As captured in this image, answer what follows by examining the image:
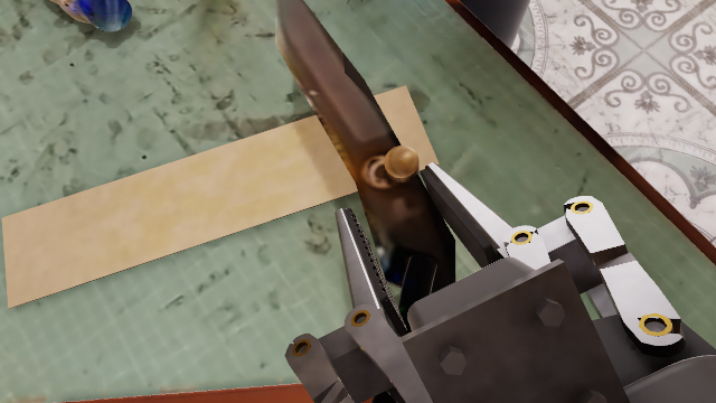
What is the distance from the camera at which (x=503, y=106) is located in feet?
1.041

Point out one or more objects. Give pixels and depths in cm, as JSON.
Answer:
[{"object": "cream leather strip", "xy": [170, 225], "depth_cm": 30.5}]

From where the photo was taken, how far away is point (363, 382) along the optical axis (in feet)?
0.452

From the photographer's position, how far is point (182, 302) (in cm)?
29.0

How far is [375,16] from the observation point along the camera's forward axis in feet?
1.144

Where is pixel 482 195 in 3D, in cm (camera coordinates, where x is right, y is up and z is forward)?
(8.2, 0.4, 29.9)

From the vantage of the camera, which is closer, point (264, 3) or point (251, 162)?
point (251, 162)

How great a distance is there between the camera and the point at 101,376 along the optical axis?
28.0 centimetres

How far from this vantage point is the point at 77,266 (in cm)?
30.0

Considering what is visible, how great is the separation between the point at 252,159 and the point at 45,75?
18.7cm

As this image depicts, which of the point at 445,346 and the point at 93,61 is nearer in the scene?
the point at 445,346

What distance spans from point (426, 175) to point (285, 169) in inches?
5.67

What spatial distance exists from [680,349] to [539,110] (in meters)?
0.248

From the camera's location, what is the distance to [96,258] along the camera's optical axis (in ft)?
0.989

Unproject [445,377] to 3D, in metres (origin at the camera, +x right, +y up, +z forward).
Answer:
(0.013, -0.027, 0.069)

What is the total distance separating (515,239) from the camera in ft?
0.437

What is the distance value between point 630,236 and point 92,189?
1.178 ft

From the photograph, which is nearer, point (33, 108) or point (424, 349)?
point (424, 349)
